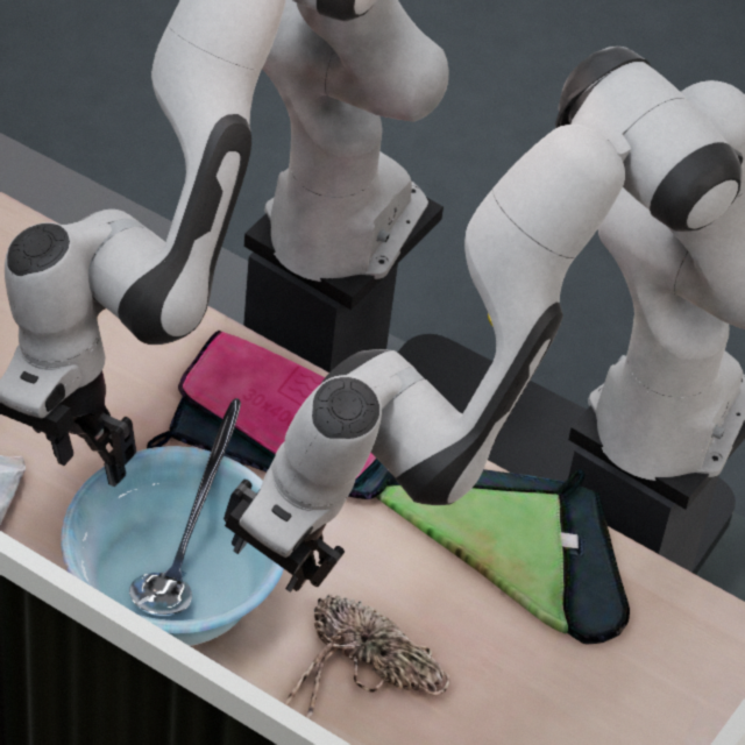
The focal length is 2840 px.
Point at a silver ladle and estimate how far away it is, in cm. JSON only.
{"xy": [226, 435], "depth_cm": 330.1}
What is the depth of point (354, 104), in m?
3.366
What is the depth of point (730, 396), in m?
3.459
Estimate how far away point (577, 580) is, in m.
3.340
